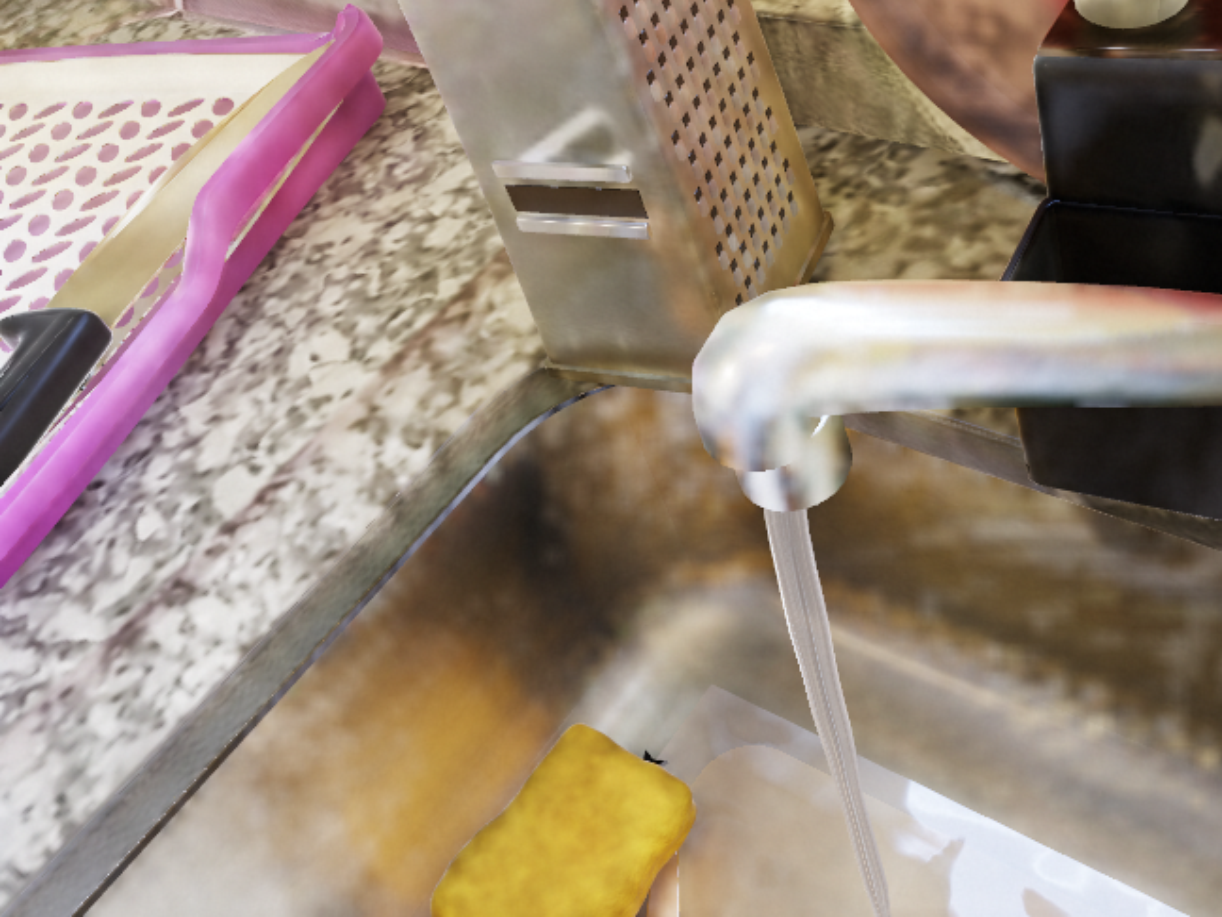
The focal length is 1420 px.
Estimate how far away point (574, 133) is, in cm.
39.4
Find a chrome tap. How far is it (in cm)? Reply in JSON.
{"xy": [1194, 353], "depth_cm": 25.4}
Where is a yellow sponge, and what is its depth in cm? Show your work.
Pixel: (527, 863)
Edges: (501, 811), (641, 903)
Size in pixels = √((641 - 501)² + (903 - 811)²) = 168 px
Real size ≈ 5.8 cm
Distance = focal length · real size / size in pixels = 1420 · 5.8 / 168 = 49.0 cm
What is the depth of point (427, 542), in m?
0.480
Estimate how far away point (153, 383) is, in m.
0.524
